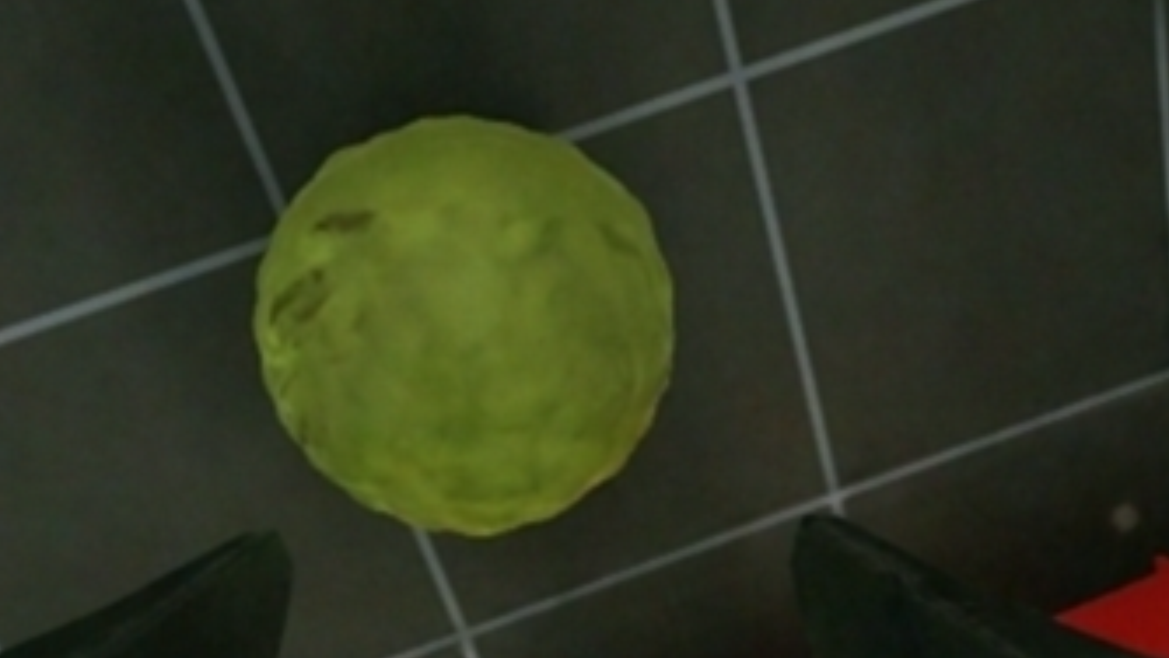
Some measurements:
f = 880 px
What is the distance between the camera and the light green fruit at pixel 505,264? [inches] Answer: 5.2
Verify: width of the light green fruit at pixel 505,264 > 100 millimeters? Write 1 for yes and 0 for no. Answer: 0
